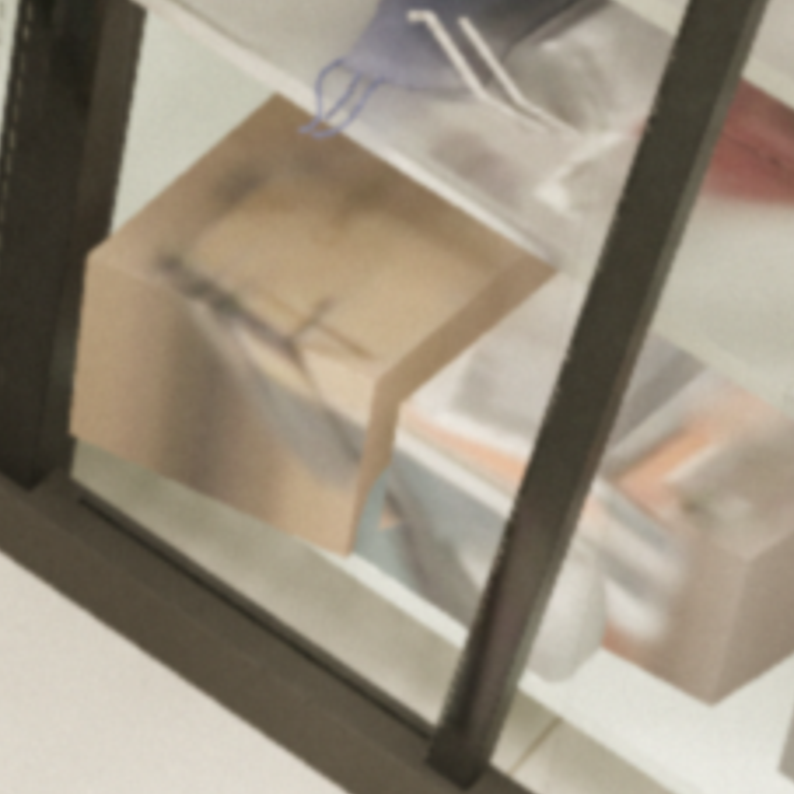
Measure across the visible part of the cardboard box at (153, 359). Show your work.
Real size ≈ 14.3 cm
Edges: (80, 326), (286, 419)
Apparent size = √((286 - 80)² + (419 - 326)²) = 226 px
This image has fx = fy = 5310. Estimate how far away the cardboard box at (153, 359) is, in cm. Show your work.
Distance from the camera = focal length × real size / apparent size = 5310 × 14.3 / 226 = 336.0 cm
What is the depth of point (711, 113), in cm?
281.0
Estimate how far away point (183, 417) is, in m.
3.30
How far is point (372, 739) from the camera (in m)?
3.35
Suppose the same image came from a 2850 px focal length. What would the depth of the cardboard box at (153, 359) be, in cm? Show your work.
Distance from the camera = focal length × real size / apparent size = 2850 × 14.3 / 226 = 180.3 cm
